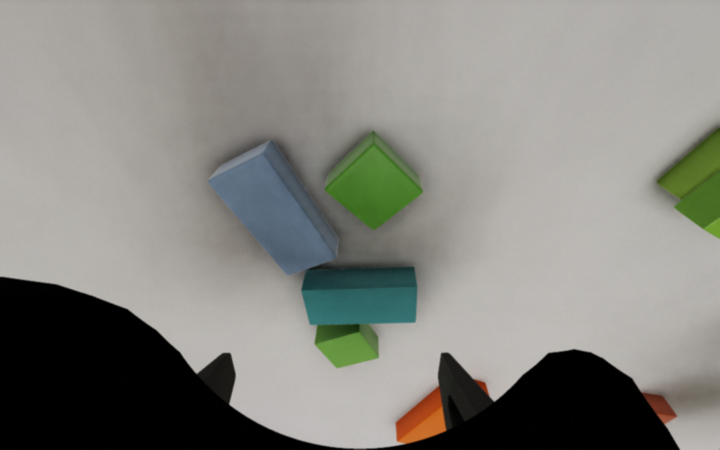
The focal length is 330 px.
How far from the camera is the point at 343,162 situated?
0.134 meters

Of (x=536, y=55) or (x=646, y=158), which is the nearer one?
(x=536, y=55)

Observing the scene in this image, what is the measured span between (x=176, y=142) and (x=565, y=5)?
150mm

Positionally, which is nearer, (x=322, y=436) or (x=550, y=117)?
(x=550, y=117)

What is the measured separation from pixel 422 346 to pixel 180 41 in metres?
0.203

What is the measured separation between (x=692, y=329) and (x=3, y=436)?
11.37 inches

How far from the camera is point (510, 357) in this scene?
0.219 meters

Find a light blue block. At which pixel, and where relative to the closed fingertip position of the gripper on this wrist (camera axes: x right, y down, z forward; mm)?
[253, 175], offset (-32, -75, -6)

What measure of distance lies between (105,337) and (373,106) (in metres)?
0.123

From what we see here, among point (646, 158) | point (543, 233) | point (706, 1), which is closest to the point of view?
point (706, 1)

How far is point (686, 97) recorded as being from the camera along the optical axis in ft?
0.396

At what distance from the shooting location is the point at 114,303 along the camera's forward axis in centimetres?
19.7

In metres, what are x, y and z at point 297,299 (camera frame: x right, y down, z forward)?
(-0.036, 0.044, 0.191)

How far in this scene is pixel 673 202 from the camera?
147 mm

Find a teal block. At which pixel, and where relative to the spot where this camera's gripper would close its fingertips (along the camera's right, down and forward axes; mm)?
(388, 303), offset (24, -16, 35)

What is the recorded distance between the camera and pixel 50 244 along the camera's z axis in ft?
0.561

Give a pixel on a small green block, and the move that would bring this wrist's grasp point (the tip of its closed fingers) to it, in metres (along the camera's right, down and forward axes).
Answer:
(365, 193), offset (0.012, -0.069, -0.003)

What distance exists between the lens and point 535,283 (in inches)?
7.03

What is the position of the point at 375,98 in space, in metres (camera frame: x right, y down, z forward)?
(0.006, -0.048, 0.124)

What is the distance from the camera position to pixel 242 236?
16.5 centimetres
